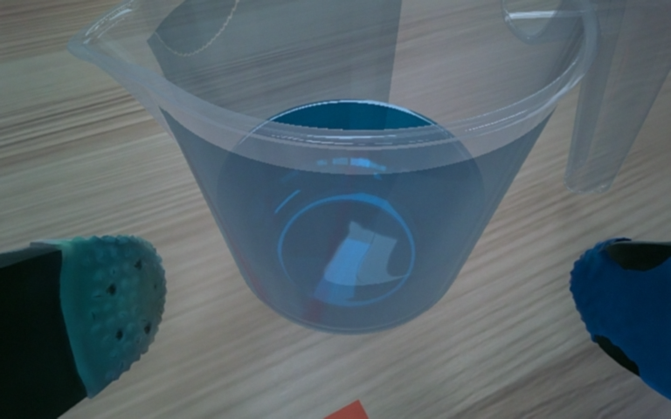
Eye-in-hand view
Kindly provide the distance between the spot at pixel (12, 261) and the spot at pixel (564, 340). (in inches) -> 5.5
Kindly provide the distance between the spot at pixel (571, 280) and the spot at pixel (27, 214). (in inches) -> 7.2
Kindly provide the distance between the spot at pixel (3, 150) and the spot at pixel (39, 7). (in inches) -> 5.4
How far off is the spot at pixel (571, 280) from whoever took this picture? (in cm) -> 10.2
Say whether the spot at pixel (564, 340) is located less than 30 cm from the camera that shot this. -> Yes
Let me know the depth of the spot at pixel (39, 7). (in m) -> 0.275
